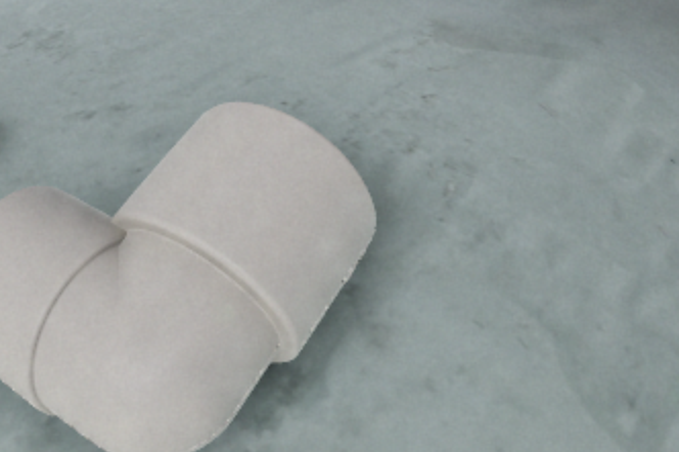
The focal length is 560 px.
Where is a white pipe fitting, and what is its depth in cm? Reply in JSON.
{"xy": [219, 213], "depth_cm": 7.1}
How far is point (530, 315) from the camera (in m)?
0.10
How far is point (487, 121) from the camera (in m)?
0.15
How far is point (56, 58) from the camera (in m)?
0.17
